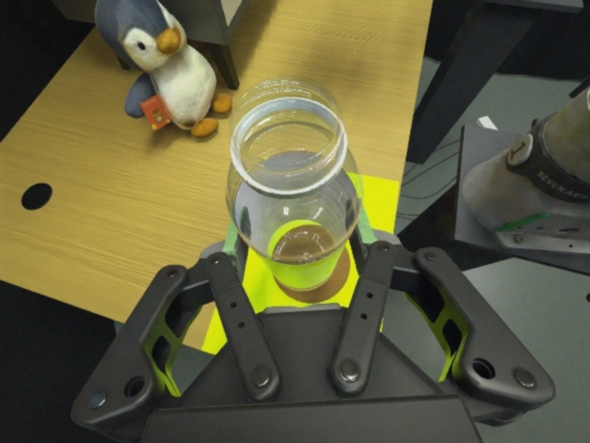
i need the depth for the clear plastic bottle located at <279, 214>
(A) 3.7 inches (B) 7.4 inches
A
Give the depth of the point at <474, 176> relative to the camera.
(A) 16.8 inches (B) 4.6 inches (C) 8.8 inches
A
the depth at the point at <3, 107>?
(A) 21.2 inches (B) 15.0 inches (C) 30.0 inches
A
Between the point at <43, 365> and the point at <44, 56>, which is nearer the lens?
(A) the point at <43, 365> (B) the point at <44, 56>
B
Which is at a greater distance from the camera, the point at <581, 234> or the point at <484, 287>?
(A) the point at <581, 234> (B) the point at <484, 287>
B
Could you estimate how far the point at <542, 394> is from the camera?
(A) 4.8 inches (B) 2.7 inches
B
